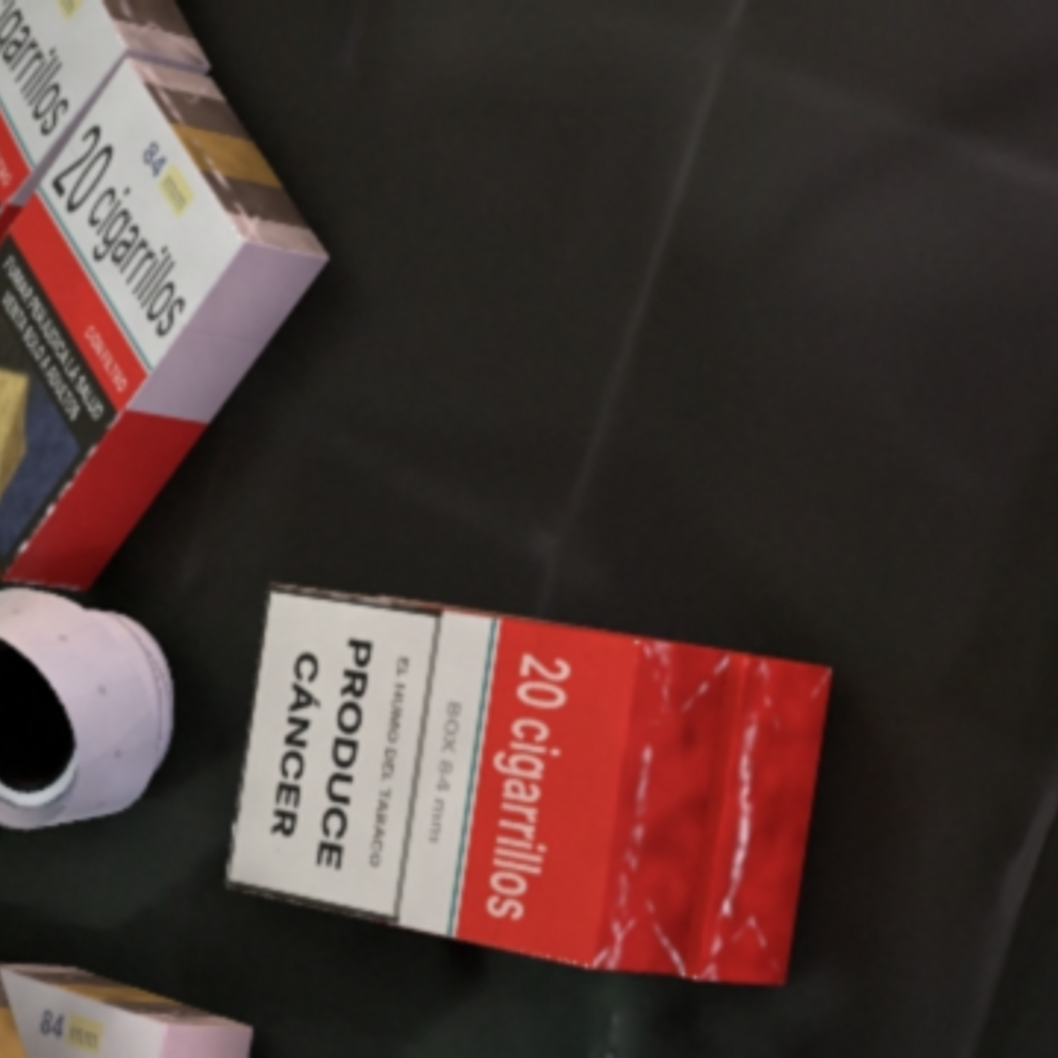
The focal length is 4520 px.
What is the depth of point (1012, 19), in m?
0.757
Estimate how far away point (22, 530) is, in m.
0.890
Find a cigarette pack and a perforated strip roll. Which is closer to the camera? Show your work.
Cigarette pack: at (459, 715), depth ≈ 76.6 cm
Perforated strip roll: at (107, 665), depth ≈ 86.7 cm
Compare the depths: 76.6 < 86.7
Closer to the camera: cigarette pack
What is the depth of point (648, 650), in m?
0.740
